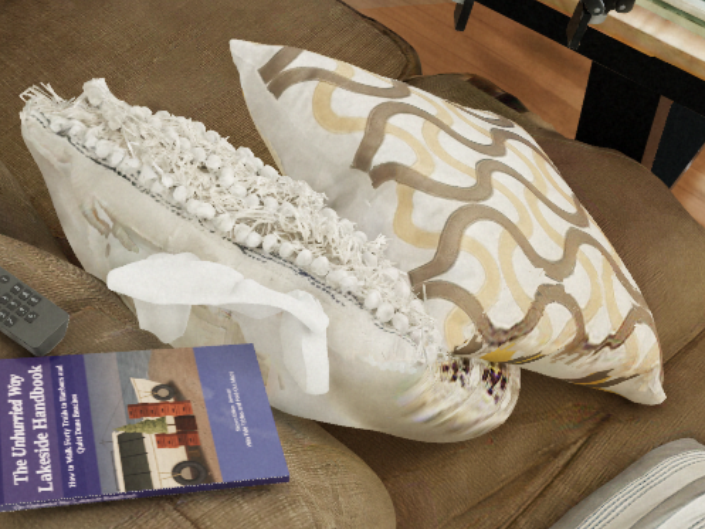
Question: How far apart are the blue booklet at (100, 437) and the white cloth at (145, 281) in real space, point to point, in cm? Answer in JSON.
Answer: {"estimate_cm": 14.3}

Question: Which is closer to the camera if you compare the blue booklet at (100, 437) and the point at (7, 244)? Answer in JSON.
Answer: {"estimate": "blue booklet at (100, 437)"}

Question: Camera distance of the point at (546, 250), in cm? Answer in JSON.
Answer: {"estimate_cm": 126.2}

Question: I'd like the distance from the camera to the white cloth at (145, 281). [cm] Answer in JSON.
Answer: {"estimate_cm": 104.2}

Question: Range to the point at (586, 360), in cm? Answer in JSON.
Answer: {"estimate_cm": 133.4}

